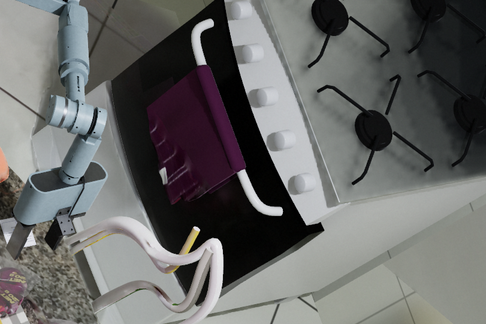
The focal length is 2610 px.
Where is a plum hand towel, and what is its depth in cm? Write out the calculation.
Pixel: (201, 143)
Edge pixels: (172, 87), (211, 193)
Size in pixels = √((211 − 172)² + (193 − 87)²) = 113 px
Real size ≈ 22.8 cm
Distance from the camera = focal length × real size / size in pixels = 2610 × 22.8 / 113 = 526.6 cm
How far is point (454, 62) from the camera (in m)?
5.266
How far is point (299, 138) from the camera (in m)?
5.018
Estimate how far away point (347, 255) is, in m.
5.618
